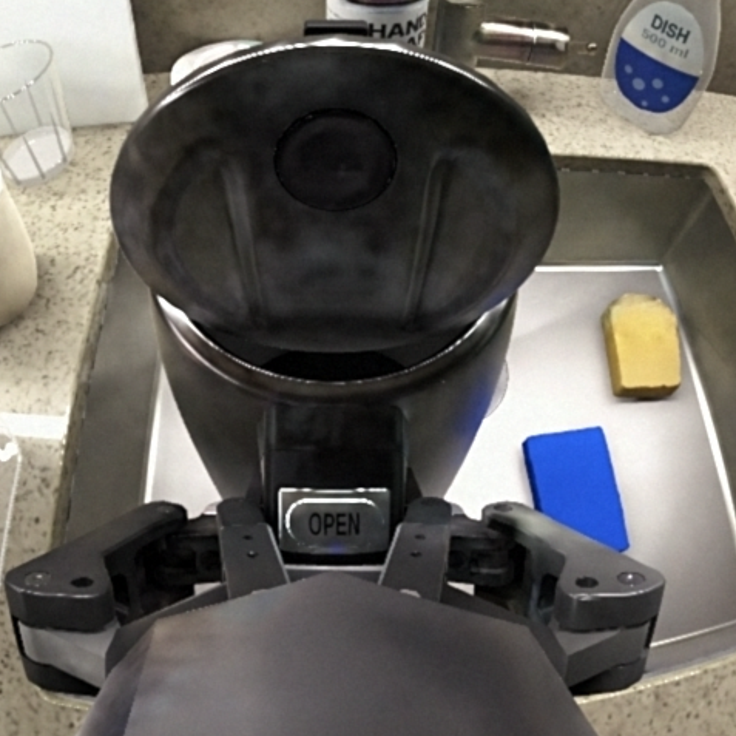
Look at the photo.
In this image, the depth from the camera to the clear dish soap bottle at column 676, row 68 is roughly 15.9 in.
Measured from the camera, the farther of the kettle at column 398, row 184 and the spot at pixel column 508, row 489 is the spot at pixel column 508, row 489.
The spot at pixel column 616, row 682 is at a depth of 4.2 in.
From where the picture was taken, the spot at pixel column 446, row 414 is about 7.1 in away.
